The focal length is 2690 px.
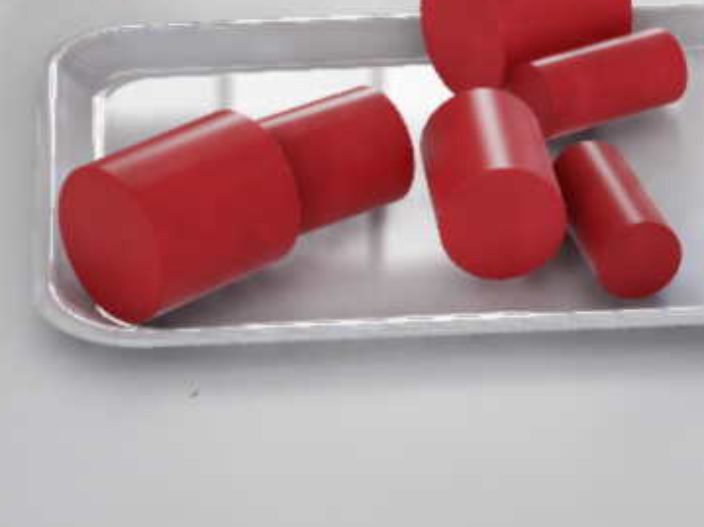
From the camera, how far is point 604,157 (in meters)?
0.757

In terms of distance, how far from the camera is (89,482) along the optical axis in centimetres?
66.5

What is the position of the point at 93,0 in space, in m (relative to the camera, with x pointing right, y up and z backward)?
(-0.088, 0.089, -0.913)

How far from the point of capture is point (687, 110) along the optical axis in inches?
32.90

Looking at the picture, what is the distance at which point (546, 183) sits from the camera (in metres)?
0.731

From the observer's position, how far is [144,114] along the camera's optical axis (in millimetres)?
833

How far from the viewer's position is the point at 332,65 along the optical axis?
86.3cm

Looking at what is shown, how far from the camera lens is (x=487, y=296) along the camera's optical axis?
739 millimetres

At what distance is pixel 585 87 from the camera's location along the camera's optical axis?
2.649 ft

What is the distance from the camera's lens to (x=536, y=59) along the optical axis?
0.821 meters
